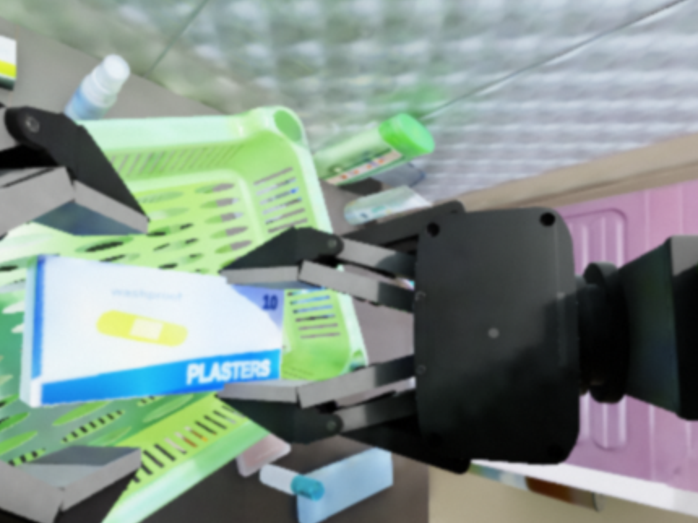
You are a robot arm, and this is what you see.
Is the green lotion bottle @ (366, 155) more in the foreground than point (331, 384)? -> no
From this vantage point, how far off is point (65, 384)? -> 128 mm
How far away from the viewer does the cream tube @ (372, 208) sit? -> 583 mm
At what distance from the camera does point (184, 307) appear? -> 162 mm
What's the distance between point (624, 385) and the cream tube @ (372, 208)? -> 467 mm
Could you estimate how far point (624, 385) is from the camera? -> 132 mm
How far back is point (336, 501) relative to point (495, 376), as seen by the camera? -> 383 mm
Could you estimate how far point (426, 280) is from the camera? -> 140 mm
